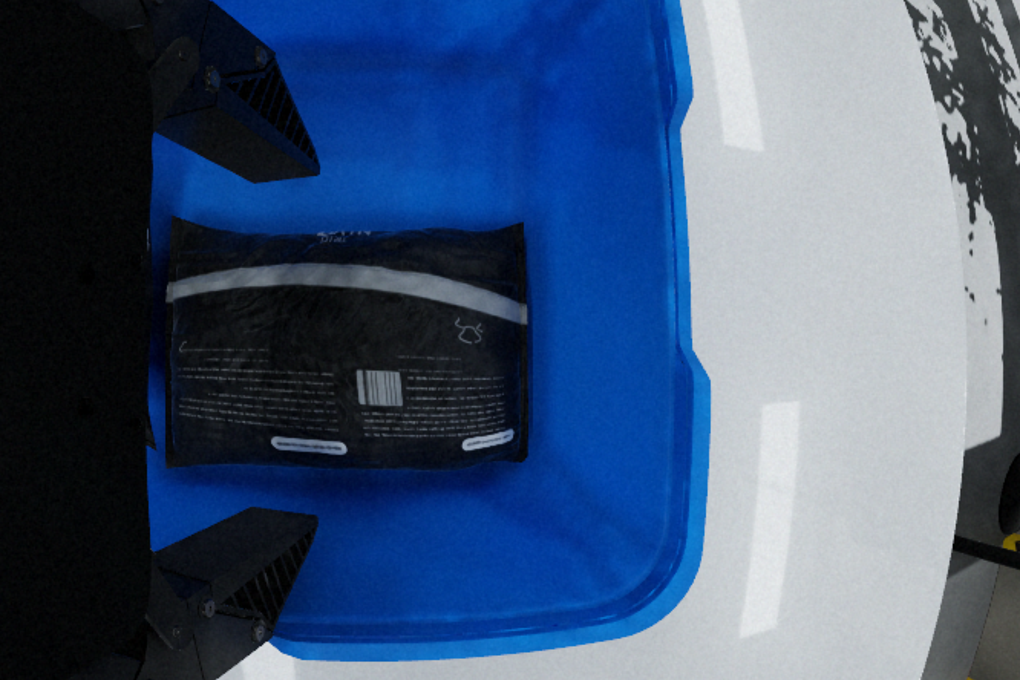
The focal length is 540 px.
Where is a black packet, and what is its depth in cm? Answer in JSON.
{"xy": [282, 340], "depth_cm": 15.8}
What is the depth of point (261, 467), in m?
0.19
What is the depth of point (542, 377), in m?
0.20
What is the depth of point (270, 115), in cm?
12.6
